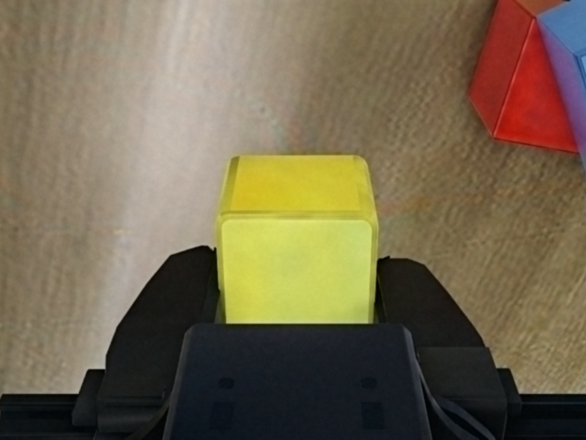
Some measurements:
What's the distance to pixel <255, 275> from the camera position, in m? Round it.
0.15
the camera and pixel <68, 219> less than 0.3 m apart?
yes
depth of pixel <65, 106> relative to pixel <363, 180>, how much more
I need it in m. Round it.
0.07
